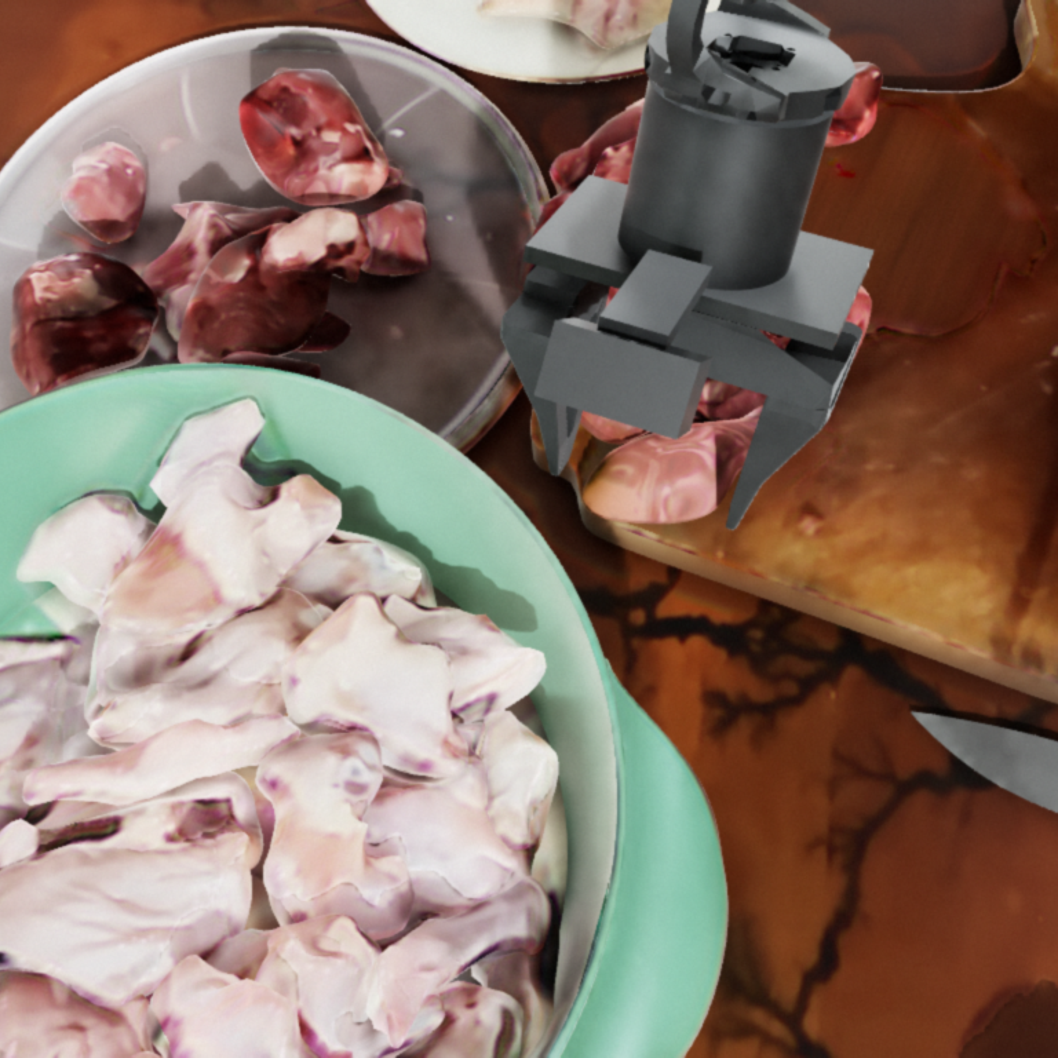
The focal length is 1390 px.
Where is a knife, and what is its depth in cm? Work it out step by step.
Location: (1014, 763)
Opposite edges: (1004, 789), (1023, 733)
Span in the image = sqrt((1023 - 1004)^2 + (789 - 733)^2) = 59 px
Actual span ≈ 2.2 cm
Depth = focal length * actual span / span in the image = 1390 * 2.2 / 59 = 51.8 cm
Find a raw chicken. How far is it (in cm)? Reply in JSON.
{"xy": [205, 561], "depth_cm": 46.7}
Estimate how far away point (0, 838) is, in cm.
44.8
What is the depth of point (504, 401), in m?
0.584
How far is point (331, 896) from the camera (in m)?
0.411
